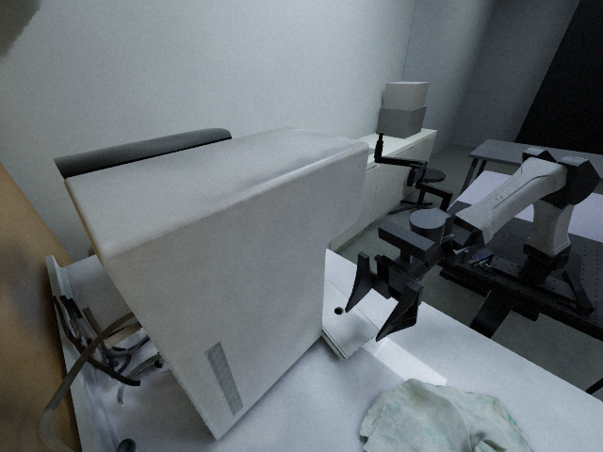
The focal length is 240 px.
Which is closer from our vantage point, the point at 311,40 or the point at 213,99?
the point at 213,99

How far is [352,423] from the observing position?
0.384 meters

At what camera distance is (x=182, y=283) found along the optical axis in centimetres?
20.6

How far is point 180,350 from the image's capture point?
233mm

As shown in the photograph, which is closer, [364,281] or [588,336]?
[364,281]

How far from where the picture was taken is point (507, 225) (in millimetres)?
971

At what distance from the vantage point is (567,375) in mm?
1216

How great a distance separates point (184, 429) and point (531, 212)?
146.0 centimetres

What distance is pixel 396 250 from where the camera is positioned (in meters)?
2.059

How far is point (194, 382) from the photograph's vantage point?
26.7 cm

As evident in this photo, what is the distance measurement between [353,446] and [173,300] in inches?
14.28

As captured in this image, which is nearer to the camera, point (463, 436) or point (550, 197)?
point (463, 436)

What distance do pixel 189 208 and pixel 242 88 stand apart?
138.2cm

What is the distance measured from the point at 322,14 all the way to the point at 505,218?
1.722m

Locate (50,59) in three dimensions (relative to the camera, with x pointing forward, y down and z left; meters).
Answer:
(0.816, -0.568, 0.858)

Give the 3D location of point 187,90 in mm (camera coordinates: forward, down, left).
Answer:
(1145, -648, 544)

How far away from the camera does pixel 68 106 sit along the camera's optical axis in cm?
88.7
